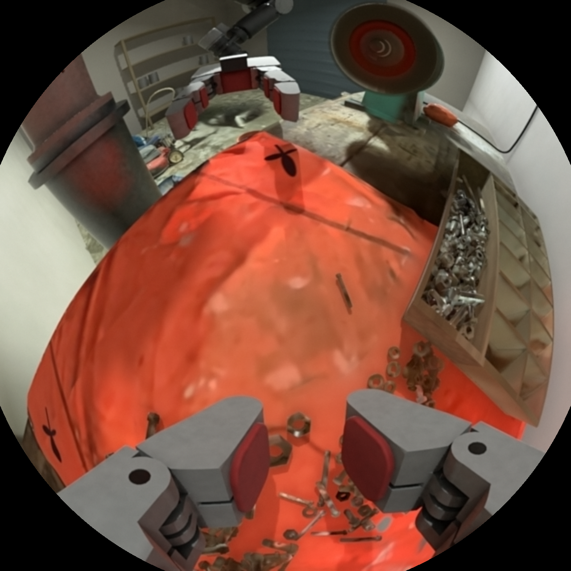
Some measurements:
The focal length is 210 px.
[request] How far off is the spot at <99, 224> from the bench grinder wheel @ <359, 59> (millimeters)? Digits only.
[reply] 432
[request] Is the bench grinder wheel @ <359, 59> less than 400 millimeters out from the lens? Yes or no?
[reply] yes
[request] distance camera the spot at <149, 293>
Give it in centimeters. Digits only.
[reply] 16
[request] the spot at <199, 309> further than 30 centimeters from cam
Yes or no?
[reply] no
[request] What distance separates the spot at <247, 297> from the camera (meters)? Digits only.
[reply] 0.16
